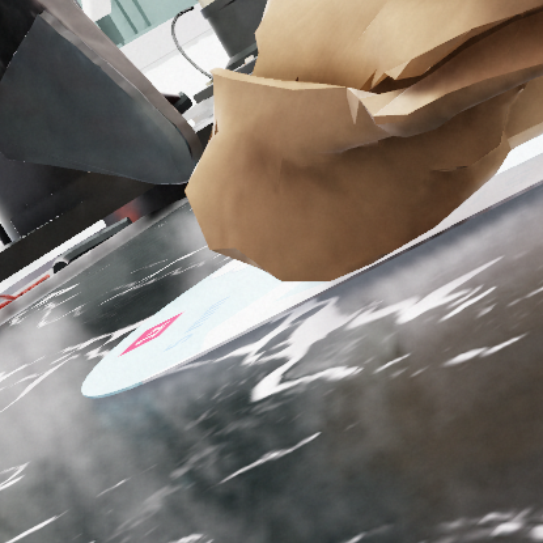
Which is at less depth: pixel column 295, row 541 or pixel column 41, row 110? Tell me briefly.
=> Closer: pixel column 295, row 541
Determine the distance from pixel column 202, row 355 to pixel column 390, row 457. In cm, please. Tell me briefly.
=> Best guess: 8.9 cm.
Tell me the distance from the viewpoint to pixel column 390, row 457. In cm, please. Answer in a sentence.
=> It's 11.8 cm away.
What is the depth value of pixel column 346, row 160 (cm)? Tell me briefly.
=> Estimated at 17.1 cm.
